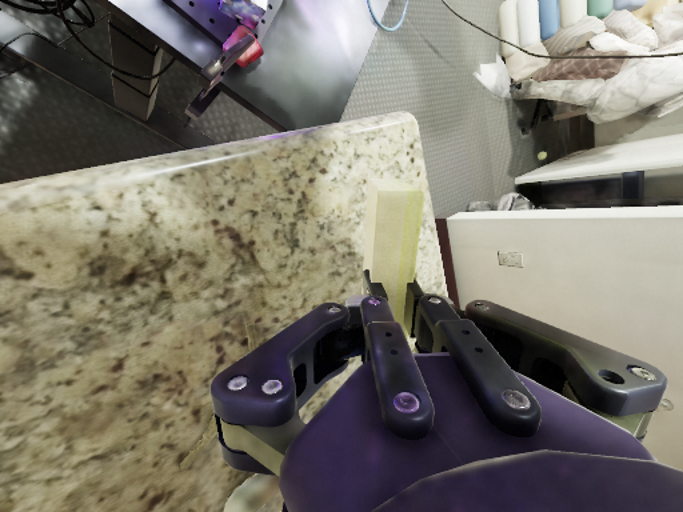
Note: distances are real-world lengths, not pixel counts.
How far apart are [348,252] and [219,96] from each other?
1.09m

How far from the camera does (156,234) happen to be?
0.18m

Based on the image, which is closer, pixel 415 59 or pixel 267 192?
pixel 267 192

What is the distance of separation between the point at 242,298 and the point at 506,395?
0.603 ft

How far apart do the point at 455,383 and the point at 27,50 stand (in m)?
1.17

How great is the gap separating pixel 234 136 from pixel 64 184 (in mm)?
1074

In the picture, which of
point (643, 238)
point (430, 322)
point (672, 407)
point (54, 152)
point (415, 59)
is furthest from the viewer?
point (415, 59)

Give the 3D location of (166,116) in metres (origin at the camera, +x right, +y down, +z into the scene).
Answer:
(-0.535, -0.425, 0.910)

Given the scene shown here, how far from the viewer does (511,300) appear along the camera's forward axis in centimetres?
159.9

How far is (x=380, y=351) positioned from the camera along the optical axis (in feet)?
0.29

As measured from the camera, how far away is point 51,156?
33.21 inches

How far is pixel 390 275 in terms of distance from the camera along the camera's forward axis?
0.486 ft

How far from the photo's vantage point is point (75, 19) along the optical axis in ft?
2.77

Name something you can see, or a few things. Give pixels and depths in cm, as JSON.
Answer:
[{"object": "kitchen sponge", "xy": [399, 203], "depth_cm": 13.6}]

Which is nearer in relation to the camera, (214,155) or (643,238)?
(214,155)

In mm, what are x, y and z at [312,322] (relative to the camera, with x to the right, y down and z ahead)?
(-11, 25, 111)

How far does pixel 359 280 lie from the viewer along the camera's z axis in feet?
0.92

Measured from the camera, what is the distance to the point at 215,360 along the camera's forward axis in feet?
0.69
